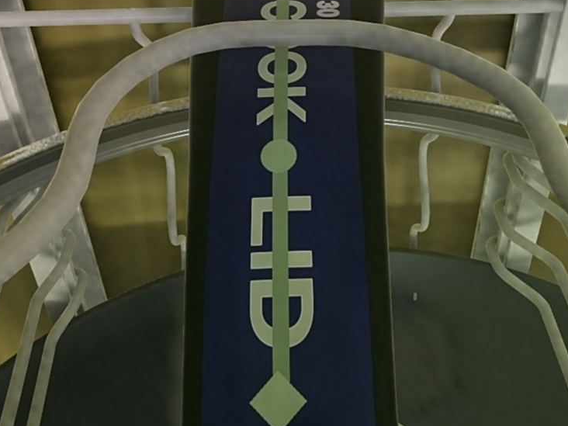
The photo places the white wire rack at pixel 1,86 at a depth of 22.2cm.
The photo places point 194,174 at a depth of 12.0cm.
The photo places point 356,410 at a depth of 9.9cm.
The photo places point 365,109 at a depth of 12.6cm.
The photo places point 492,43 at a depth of 25.7cm.
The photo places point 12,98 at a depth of 22.5cm.
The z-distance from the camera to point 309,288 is 10.6cm.
